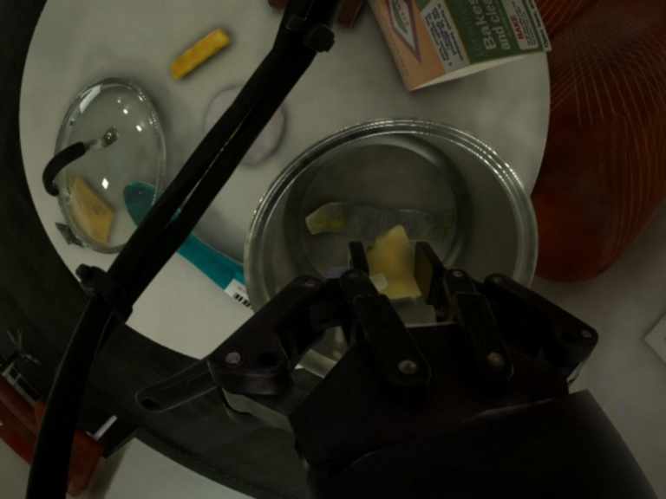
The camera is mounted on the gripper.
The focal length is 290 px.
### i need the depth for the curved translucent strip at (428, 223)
9.5 inches

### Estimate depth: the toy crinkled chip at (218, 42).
7.0 inches

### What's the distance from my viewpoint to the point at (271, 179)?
9.3 inches

